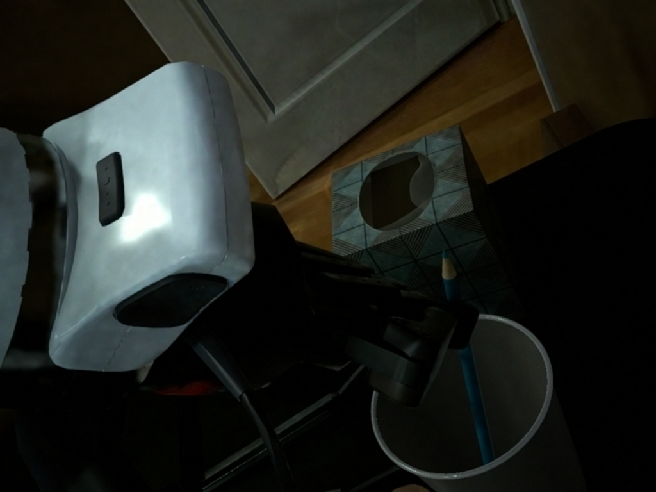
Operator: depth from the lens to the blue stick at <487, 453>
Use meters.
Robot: 0.442 metres
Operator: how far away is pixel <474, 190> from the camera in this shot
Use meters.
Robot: 0.598 metres
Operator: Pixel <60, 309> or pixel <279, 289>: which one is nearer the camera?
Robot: Pixel <60, 309>
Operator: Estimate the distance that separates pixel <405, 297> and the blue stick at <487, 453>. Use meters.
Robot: 0.146 metres
